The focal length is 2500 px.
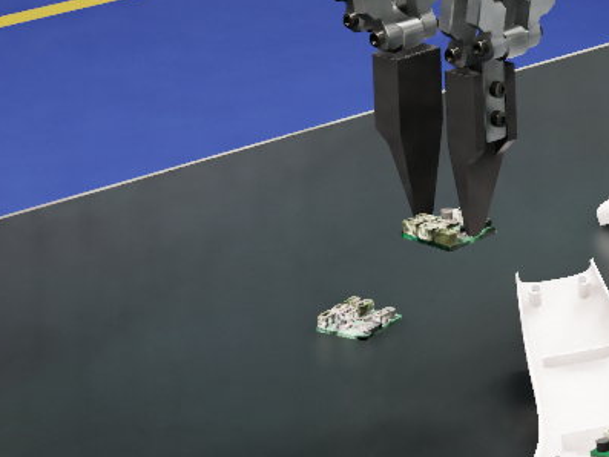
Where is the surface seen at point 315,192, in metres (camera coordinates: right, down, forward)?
(0.005, -0.016, 1.089)

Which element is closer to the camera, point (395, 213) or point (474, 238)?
point (474, 238)

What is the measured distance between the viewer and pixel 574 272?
0.983 metres

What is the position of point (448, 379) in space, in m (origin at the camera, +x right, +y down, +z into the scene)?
(0.051, 0.054, 0.890)

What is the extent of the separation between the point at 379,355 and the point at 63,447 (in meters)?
0.129

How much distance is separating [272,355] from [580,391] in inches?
4.95

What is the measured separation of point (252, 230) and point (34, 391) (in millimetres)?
176

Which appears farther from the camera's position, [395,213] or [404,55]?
[395,213]

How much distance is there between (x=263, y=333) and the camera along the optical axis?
940 millimetres

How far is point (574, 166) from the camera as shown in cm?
110.5

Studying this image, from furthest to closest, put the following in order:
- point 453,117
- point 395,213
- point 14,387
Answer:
point 395,213 > point 14,387 > point 453,117

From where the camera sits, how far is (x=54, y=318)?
38.00 inches

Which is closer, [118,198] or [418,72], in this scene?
[418,72]

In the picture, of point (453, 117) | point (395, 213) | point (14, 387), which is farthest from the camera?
point (395, 213)

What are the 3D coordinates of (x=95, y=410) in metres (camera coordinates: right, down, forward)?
(-0.073, 0.064, 0.881)

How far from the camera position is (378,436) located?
84.8 cm

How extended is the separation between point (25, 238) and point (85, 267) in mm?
47

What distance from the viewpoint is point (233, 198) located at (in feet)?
3.565

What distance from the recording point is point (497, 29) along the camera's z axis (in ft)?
2.593

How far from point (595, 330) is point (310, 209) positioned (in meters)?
0.223

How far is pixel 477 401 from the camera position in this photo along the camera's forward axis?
0.871 m

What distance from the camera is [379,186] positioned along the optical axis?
1092 mm

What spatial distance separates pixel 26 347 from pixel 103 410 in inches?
2.76
